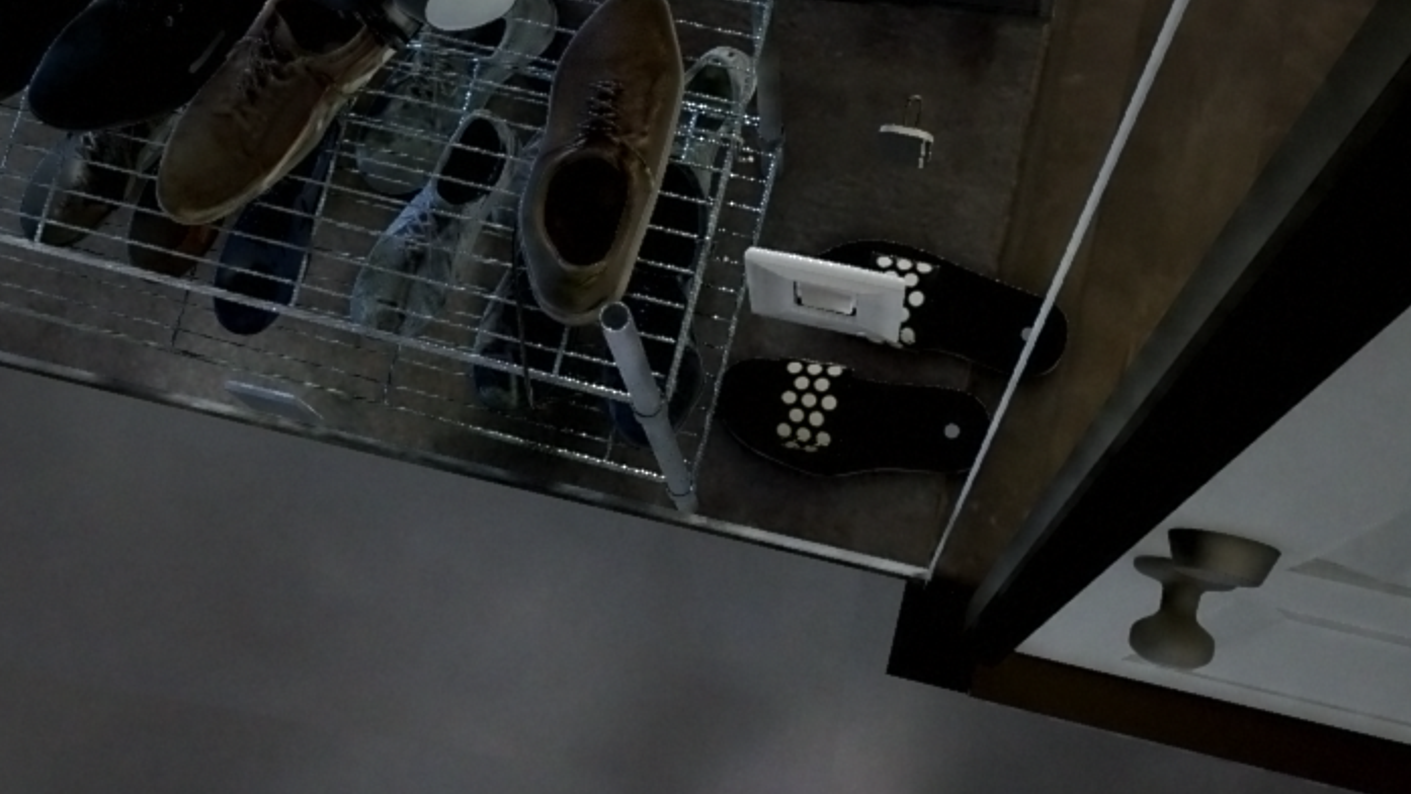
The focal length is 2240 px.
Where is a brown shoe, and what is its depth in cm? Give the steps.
Position in the image: (245, 138)
Edges: (211, 77), (307, 151)
Size in pixels = sqrt((307 - 211)**2 + (151 - 77)**2) = 121 px
True size ~ 10.3 cm
Depth = focal length * true size / size in pixels = 2240 * 10.3 / 121 = 190.7 cm
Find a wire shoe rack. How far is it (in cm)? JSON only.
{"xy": [650, 416], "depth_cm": 183.5}
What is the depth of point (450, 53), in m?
2.40
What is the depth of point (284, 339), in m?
2.51
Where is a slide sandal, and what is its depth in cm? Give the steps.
Position in the image: (944, 422)
Edges: (842, 475), (859, 376)
Size in pixels = sqrt((859 - 842)**2 + (475 - 376)**2) = 100 px
True size ~ 10.7 cm
Depth = focal length * true size / size in pixels = 2240 * 10.7 / 100 = 239.7 cm
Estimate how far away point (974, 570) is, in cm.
235.2
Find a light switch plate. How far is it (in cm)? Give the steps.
Position in the image: (806, 288)
Edges: (747, 279), (902, 310)
Size in pixels = sqrt((902 - 747)**2 + (310 - 279)**2) = 158 px
True size ~ 8.1 cm
Depth = focal length * true size / size in pixels = 2240 * 8.1 / 158 = 114.8 cm
